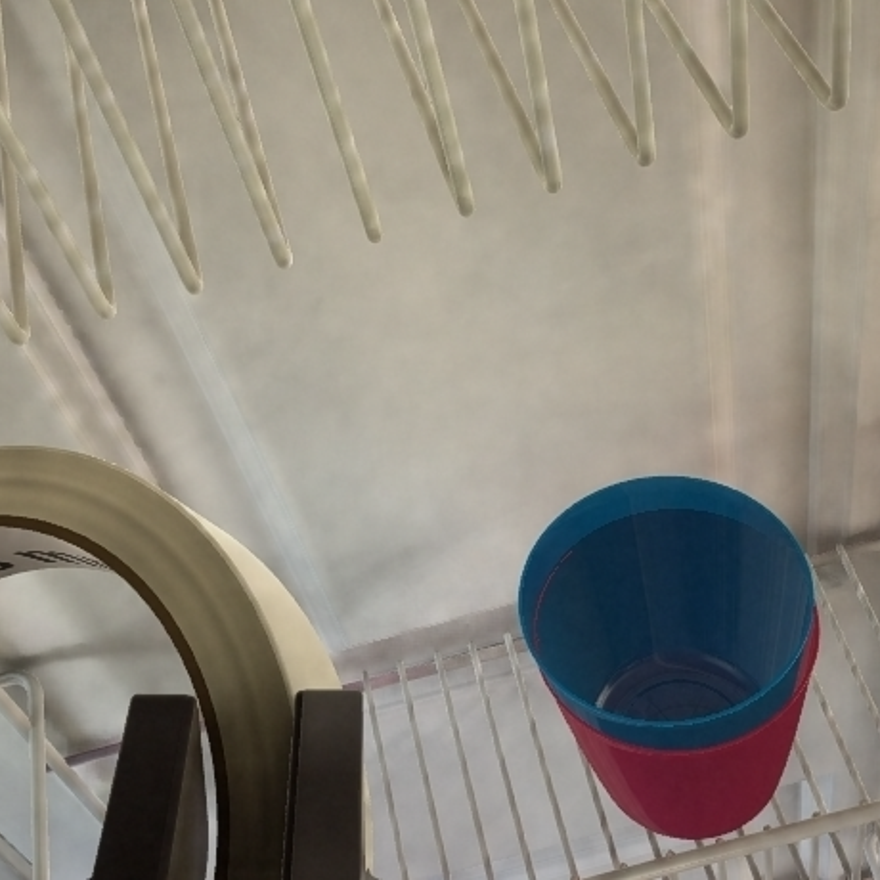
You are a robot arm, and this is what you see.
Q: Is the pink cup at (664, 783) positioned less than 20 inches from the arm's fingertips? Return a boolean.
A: true
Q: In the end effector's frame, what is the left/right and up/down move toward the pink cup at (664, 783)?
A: right by 3.8 inches / down by 6.1 inches
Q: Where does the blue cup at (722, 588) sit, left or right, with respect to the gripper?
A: right
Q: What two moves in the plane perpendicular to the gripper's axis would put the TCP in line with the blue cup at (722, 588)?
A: right by 4.8 inches / down by 5.0 inches
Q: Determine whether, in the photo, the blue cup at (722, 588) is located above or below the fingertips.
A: above
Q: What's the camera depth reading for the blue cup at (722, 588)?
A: 17.3 inches
